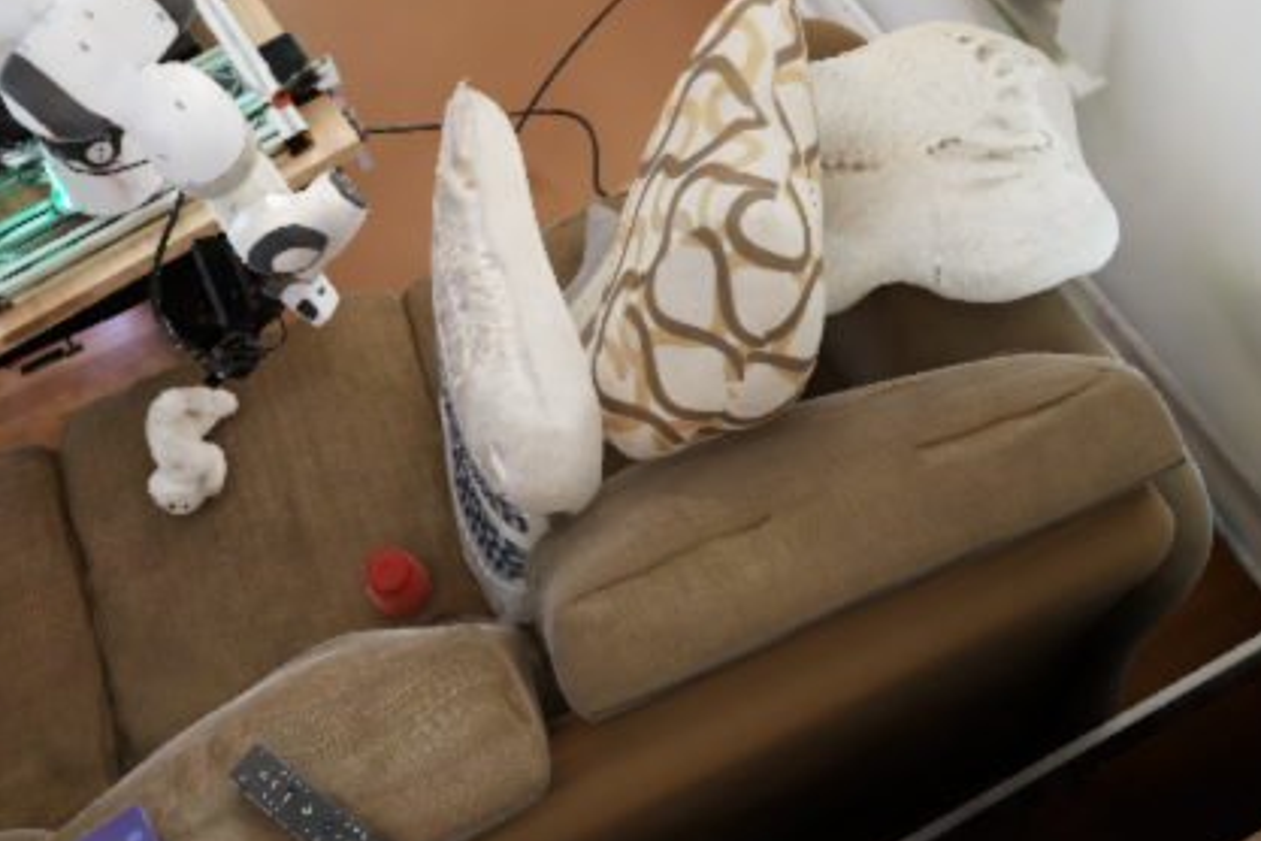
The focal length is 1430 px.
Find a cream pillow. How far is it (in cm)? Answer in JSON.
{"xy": [539, 434], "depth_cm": 151.8}
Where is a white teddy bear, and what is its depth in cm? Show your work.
Pixel: (192, 467)
Edge pixels: (172, 514), (197, 387)
Apparent size = sqrt((197 - 172)^2 + (514 - 387)^2) = 129 px
True size ≈ 17.8 cm
Distance = focal length * true size / apparent size = 1430 * 17.8 / 129 = 197.3 cm
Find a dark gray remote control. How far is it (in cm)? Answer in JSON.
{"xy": [306, 803], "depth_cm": 134.1}
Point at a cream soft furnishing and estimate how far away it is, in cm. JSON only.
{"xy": [941, 158], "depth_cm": 177.4}
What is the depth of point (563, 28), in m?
3.074
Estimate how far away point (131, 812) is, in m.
1.335
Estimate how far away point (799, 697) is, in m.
1.434
